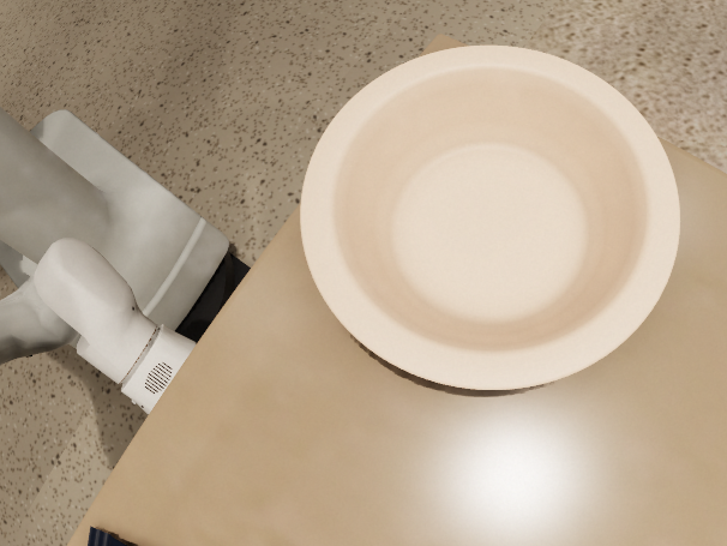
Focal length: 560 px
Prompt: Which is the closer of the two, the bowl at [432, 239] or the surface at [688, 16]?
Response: bowl at [432, 239]

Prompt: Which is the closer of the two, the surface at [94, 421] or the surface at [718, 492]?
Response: surface at [718, 492]

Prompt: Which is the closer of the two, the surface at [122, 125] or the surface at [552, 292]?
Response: surface at [552, 292]

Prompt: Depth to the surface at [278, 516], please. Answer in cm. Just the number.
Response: 23.0

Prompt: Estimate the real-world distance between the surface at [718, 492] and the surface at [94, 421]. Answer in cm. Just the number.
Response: 132.8

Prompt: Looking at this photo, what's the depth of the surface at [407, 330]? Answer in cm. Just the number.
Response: 20.7

